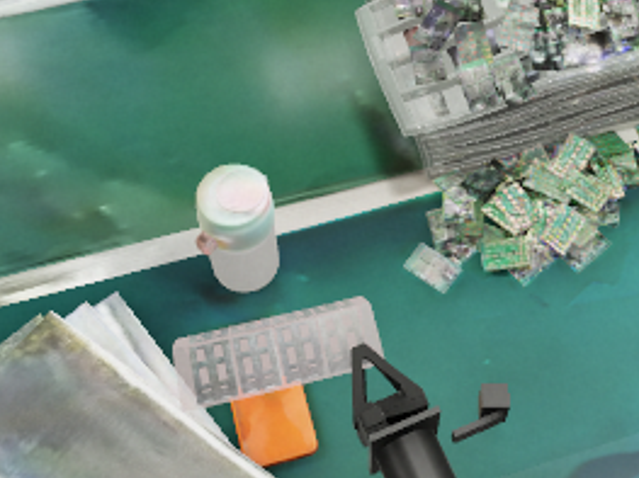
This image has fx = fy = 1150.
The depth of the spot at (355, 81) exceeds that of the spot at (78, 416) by 0.3 m.
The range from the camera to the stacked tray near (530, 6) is 1.5 m.
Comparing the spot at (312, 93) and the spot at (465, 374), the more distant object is the spot at (312, 93).
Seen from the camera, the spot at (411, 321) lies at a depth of 1.5 m.
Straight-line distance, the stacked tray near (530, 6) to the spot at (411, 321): 0.4 m.
